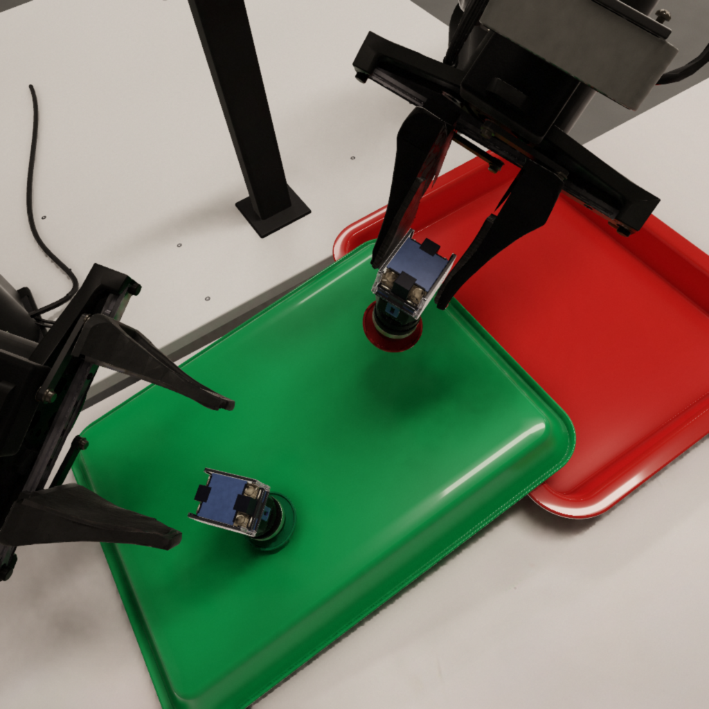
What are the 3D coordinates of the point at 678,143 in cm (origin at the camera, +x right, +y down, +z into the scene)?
(33.6, -21.8, 58.3)

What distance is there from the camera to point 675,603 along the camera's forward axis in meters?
0.365

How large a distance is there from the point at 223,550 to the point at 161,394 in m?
0.133

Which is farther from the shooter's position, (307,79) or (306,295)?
(307,79)

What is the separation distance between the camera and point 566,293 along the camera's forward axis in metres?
0.494

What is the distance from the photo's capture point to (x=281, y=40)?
0.751 m

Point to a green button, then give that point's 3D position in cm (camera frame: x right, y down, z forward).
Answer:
(271, 513), at (-5.0, 9.6, 34.1)

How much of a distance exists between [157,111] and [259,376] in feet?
1.462

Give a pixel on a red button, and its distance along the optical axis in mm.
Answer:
[395,295], 286 mm

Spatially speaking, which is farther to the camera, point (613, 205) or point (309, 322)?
point (309, 322)

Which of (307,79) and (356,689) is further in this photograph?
(307,79)

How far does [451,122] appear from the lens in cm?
27.2

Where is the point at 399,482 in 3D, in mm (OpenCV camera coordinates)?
(29, 84, 370)

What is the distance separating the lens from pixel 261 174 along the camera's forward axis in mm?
532

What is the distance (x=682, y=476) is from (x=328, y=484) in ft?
0.839

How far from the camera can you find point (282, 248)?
1.832 feet

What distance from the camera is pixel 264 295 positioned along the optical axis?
537 mm

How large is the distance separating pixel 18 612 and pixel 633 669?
1.354 feet

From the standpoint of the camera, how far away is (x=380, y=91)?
2.217 ft
